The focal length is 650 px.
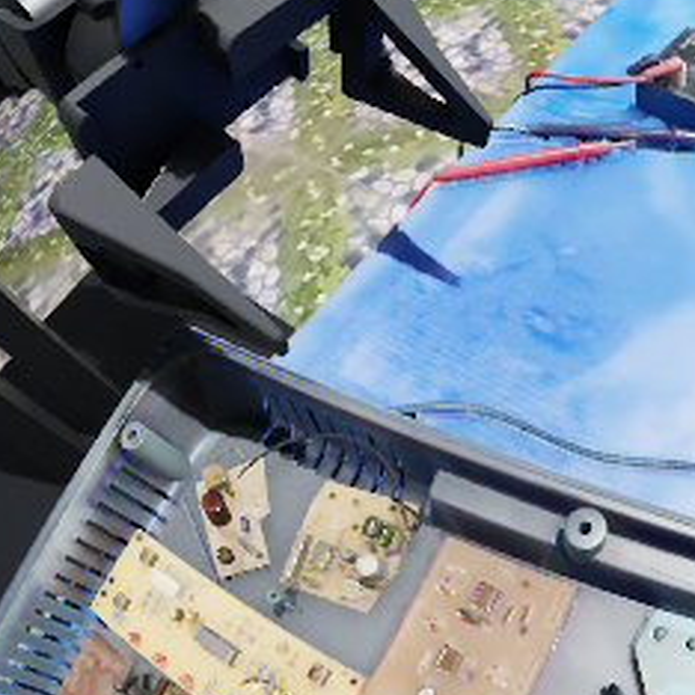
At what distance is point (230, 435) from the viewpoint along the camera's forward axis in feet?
0.921

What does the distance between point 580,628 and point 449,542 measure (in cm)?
5.6

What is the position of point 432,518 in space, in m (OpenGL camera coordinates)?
(0.030, -0.062, -0.229)

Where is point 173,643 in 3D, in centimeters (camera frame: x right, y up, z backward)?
(-7.1, -11.6, -23.3)

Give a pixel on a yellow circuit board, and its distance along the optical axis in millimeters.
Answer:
(236, 648), 224 millimeters

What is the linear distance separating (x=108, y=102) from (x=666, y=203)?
25.0cm

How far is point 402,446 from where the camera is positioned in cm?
22.3

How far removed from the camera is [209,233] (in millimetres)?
1434

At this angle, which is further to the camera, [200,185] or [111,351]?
[111,351]

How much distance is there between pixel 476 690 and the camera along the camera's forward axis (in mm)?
192

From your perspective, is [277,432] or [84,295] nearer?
[277,432]

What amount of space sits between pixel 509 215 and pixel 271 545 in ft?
0.622

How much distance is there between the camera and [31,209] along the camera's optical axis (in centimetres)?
181.6

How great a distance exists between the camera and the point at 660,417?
23.1 cm

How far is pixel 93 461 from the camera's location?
248mm

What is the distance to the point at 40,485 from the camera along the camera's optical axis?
2.912ft

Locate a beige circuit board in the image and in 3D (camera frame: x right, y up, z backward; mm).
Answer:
(372, 547), at (8, -74, -231)

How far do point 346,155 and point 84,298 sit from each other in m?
0.665

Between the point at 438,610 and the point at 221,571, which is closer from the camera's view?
the point at 438,610
